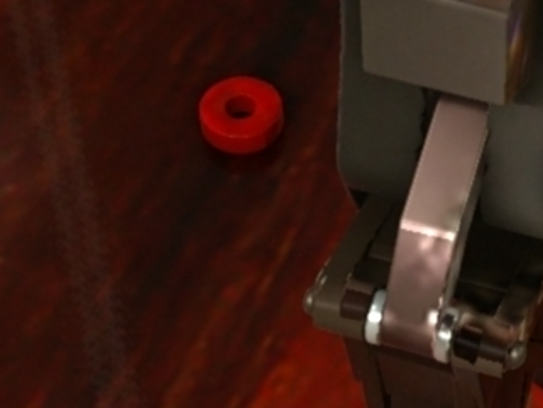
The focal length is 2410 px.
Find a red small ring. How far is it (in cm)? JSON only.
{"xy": [251, 97], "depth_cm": 73.5}
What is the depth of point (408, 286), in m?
0.452
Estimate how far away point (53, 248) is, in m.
0.711
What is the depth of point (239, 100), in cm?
73.7
